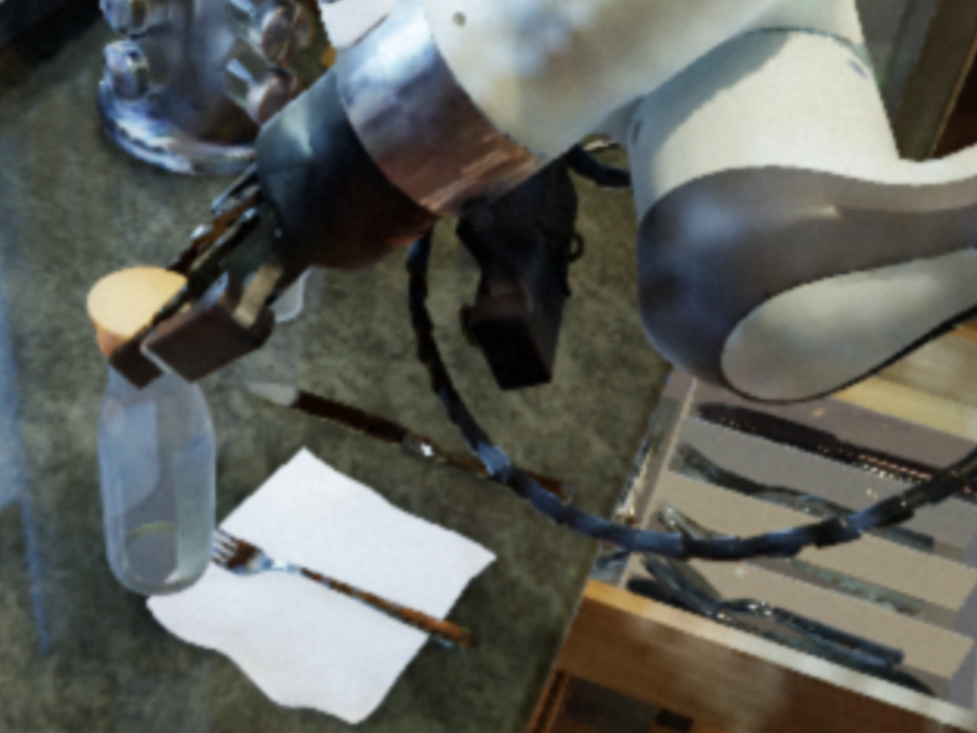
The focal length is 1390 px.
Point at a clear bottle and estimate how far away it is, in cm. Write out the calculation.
Location: (145, 441)
Edges: (100, 478), (214, 478)
Apparent size = 214 - 100 = 114 px
Real size ≈ 5.7 cm
Depth = focal length · real size / apparent size = 1390 · 5.7 / 114 = 69.5 cm
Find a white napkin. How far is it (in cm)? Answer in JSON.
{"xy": [298, 650], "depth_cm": 77.9}
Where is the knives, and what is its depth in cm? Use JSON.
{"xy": [323, 410], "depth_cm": 91.7}
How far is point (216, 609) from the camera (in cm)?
79.4
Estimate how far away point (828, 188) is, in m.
0.451
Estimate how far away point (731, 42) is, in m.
0.501
